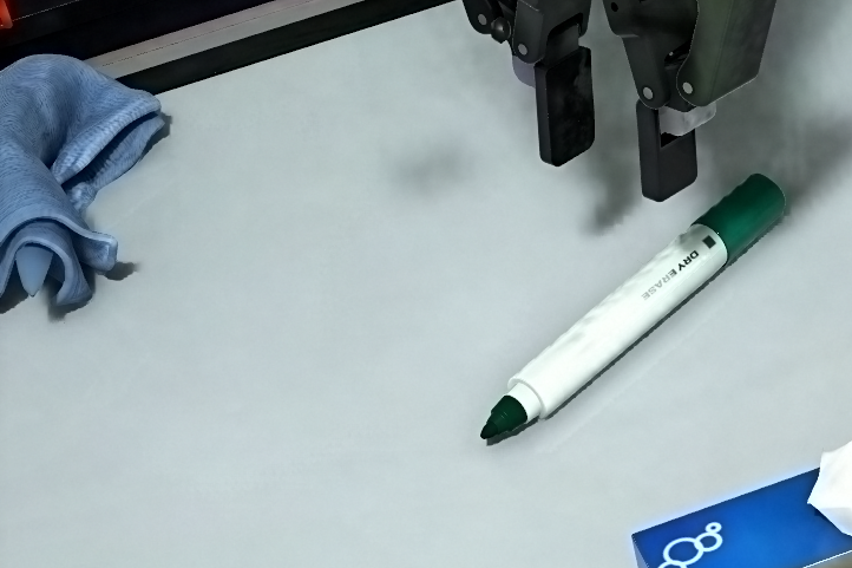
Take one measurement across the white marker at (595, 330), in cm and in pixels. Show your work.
Actual size ≈ 1.8 cm
Opposite edges: (583, 316), (617, 356)
Apparent size = √((617 − 583)² + (356 − 316)²) = 52 px
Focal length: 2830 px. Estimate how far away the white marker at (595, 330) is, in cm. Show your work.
Distance = focal length × actual size ÷ apparent size = 2830 × 1.8 ÷ 52 = 98.0 cm
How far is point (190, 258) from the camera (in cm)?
108.4
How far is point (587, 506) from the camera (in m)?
0.92
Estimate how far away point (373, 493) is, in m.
0.95
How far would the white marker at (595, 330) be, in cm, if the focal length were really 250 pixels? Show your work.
Distance = focal length × actual size ÷ apparent size = 250 × 1.8 ÷ 52 = 8.7 cm
